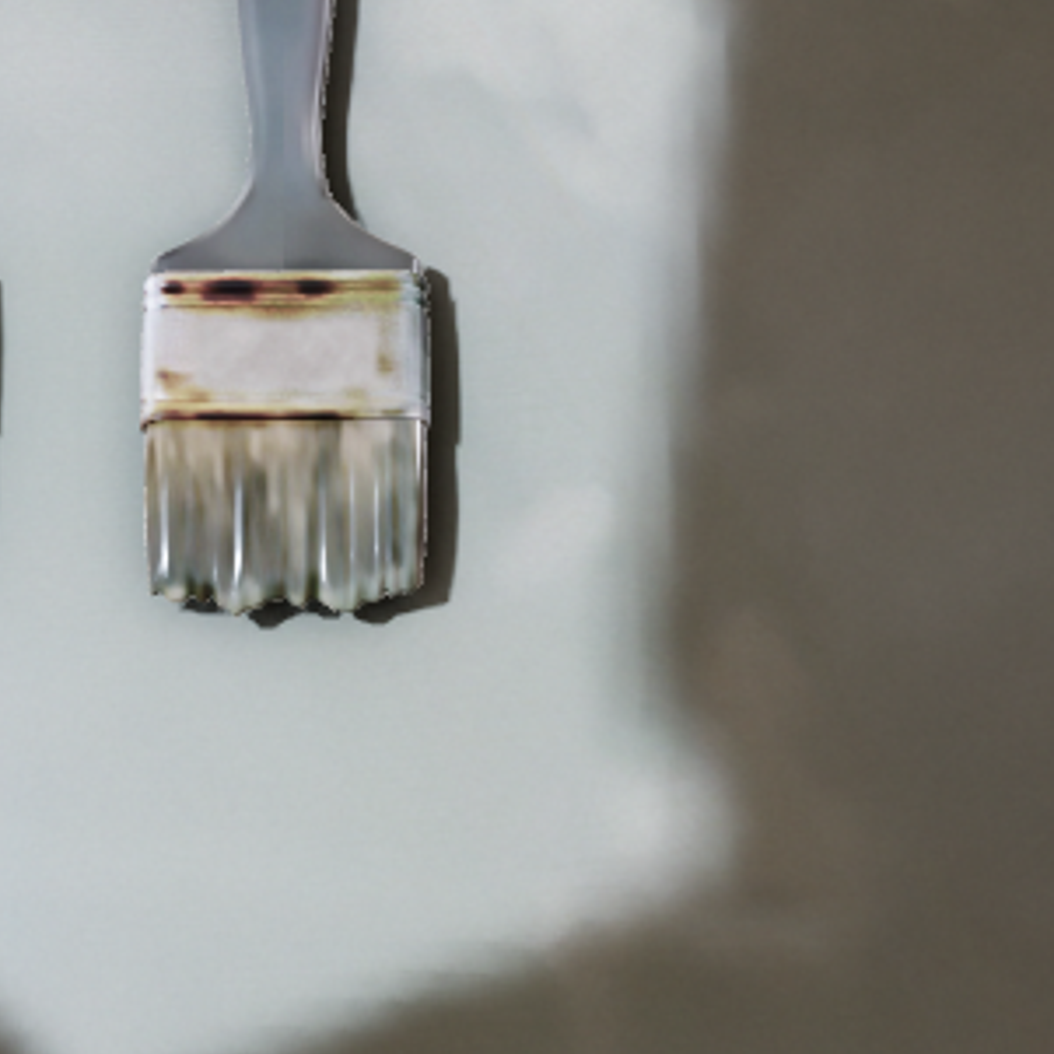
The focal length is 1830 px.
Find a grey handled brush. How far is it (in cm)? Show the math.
Location: (257, 344)
Endpoints: (144, 287), (426, 287)
Apparent size = 426 - 144 = 282 px
Real size ≈ 6.1 cm
Distance = focal length × real size / apparent size = 1830 × 6.1 / 282 = 39.6 cm
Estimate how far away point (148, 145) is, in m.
0.419
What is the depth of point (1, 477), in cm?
39.7
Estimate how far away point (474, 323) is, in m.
0.407
